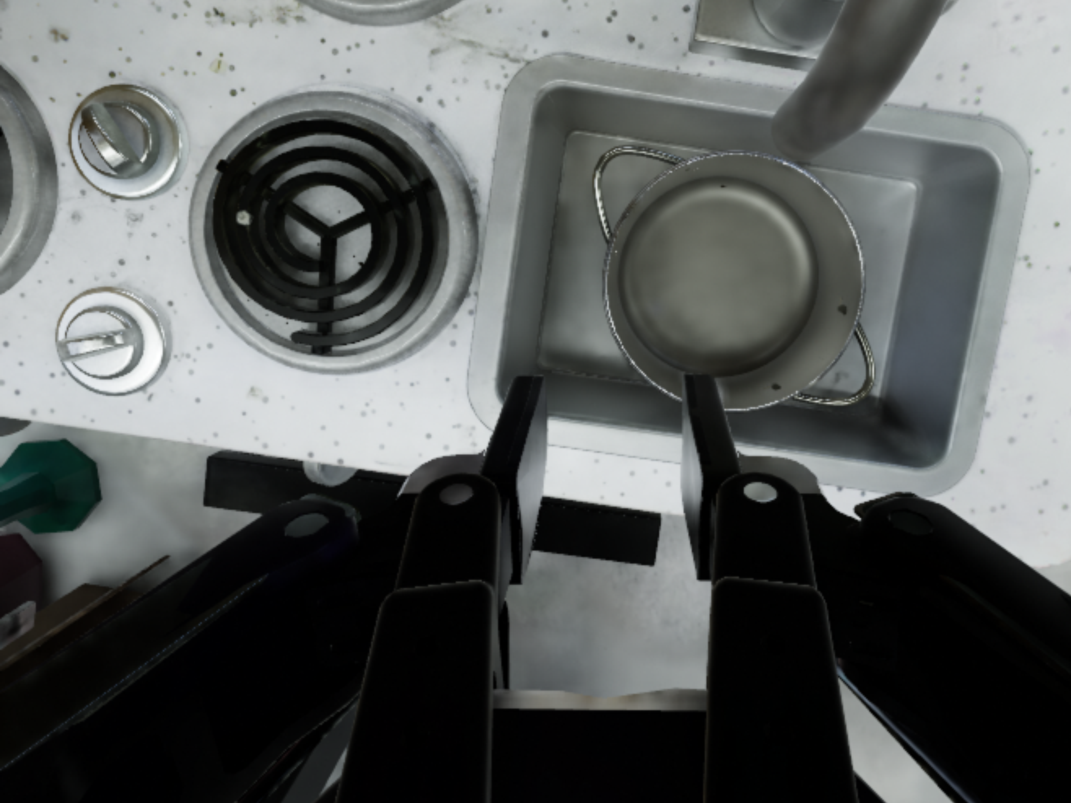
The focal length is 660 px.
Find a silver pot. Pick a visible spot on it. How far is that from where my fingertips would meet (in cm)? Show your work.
Where the fingertips would meet: pixel (612, 420), depth ≈ 14.0 cm
Silver pot: pixel (773, 279), depth ≈ 38.6 cm
Ahead = object depth - fingertip depth = 38.6 - 14.0 = 24.6 cm
Right of the fingertips ≈ 8.9 cm
Down from the fingertips ≈ -4.0 cm
Straight-line distance = √(ahead² + right² + down²) = √(24.6² + 8.9² + (-4.0)²) = 26.5 cm
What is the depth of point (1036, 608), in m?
0.073
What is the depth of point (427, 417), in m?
0.328
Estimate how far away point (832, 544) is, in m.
0.090
